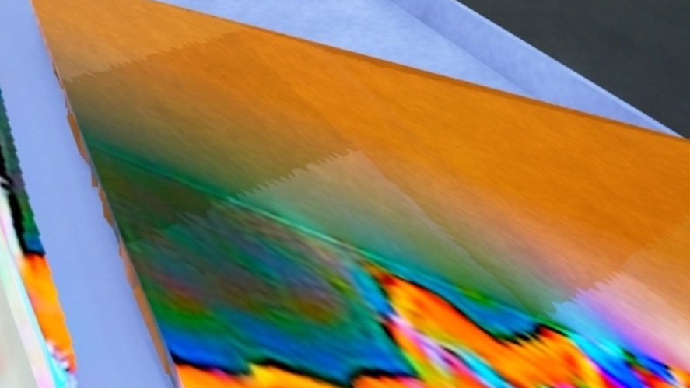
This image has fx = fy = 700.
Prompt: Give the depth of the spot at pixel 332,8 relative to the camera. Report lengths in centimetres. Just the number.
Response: 54.7

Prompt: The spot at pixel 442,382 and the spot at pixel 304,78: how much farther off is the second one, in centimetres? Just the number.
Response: 15.2

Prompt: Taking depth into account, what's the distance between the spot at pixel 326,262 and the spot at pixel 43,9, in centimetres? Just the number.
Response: 27.4

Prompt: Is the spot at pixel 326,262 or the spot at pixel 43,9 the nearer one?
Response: spot at pixel 326,262

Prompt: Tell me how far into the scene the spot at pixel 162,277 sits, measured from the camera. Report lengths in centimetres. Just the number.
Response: 26.7

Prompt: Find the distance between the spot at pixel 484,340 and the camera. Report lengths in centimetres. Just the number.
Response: 24.7

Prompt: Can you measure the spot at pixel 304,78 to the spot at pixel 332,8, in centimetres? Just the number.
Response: 18.2

